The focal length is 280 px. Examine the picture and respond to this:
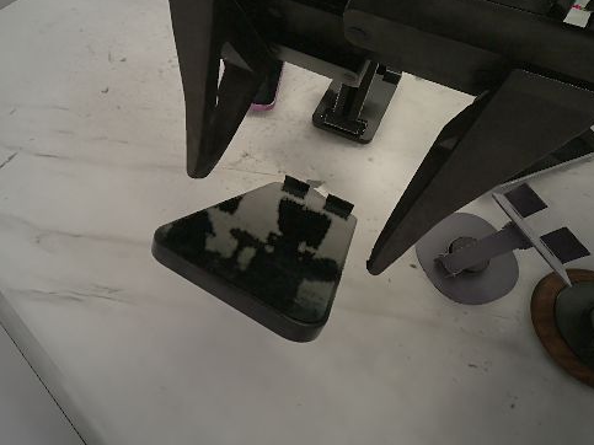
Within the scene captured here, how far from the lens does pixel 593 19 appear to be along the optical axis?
0.33 metres

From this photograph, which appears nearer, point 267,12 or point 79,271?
point 267,12

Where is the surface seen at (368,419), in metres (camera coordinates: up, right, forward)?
(-0.151, 0.052, 0.222)

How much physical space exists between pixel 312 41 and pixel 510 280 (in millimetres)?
263

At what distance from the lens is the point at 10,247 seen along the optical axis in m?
0.25

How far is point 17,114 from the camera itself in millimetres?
307

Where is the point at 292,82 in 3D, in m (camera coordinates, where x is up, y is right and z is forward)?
(0.174, -0.009, 0.343)

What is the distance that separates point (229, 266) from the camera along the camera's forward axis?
96 millimetres

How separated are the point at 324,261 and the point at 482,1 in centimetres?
9.7

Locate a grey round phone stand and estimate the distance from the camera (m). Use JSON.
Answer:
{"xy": [486, 252], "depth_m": 0.229}

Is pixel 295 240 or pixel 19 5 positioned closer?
pixel 295 240

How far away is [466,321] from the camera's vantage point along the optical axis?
0.25 m

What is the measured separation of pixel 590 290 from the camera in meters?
0.26

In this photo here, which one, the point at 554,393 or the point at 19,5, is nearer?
the point at 554,393

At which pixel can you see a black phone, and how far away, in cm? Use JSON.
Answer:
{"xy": [281, 285], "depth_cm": 9.8}

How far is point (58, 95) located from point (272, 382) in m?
0.42

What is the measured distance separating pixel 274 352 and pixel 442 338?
14.0cm

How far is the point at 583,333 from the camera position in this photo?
246 millimetres

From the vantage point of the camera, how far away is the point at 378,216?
28.4 cm
